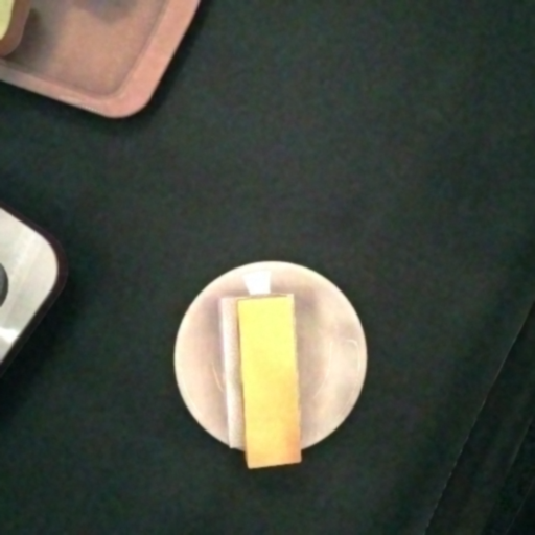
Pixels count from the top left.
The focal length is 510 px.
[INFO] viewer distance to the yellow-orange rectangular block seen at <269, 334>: 23 cm.
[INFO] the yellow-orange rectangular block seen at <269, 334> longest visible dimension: 8 cm.
